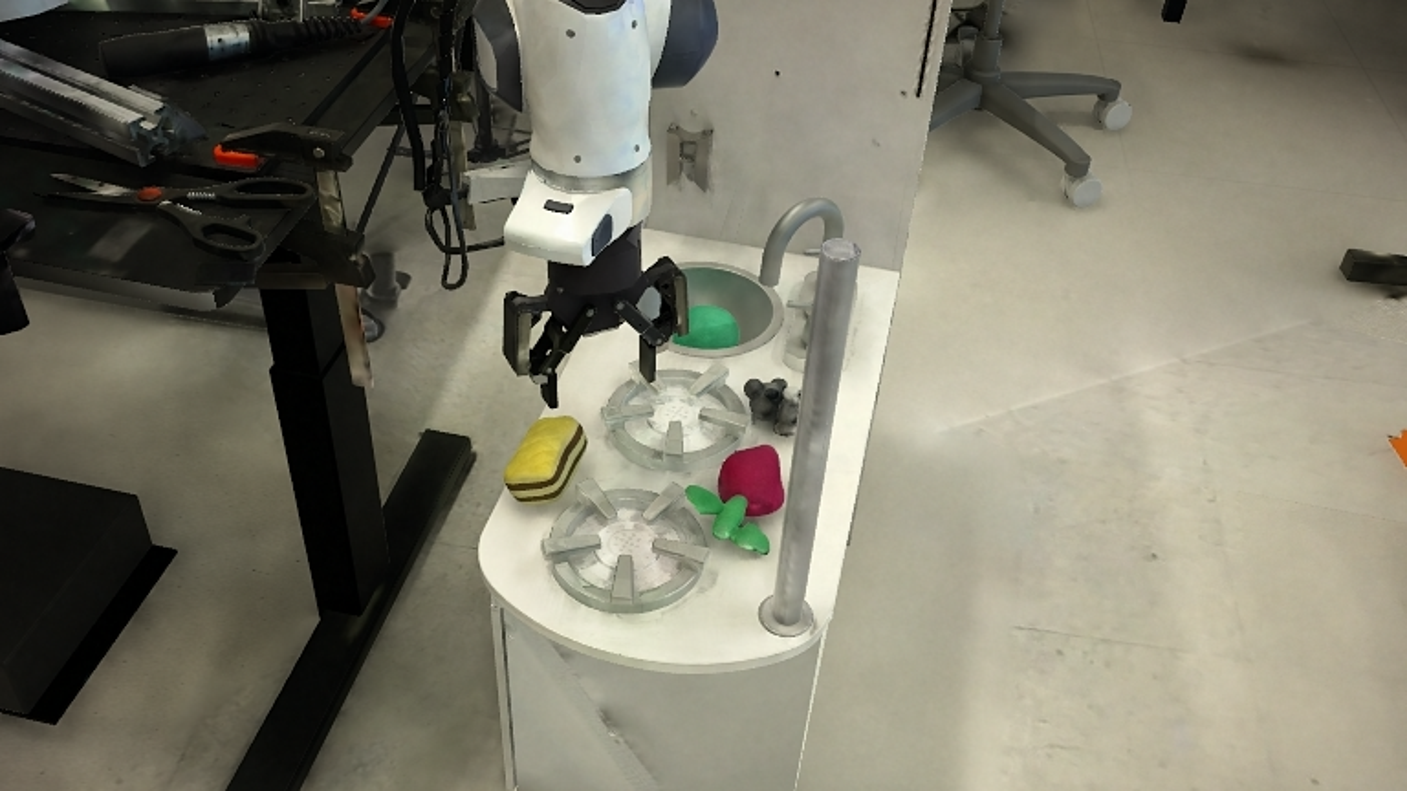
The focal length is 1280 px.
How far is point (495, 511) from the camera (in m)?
1.097
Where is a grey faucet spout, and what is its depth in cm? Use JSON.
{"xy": [785, 233], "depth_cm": 118.5}
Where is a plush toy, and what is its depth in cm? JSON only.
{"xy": [746, 480], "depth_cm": 108.6}
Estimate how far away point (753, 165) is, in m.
1.361
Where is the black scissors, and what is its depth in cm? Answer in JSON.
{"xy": [202, 227], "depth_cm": 93.5}
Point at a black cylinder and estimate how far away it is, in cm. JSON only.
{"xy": [130, 52], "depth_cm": 107.8}
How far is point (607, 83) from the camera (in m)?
0.848
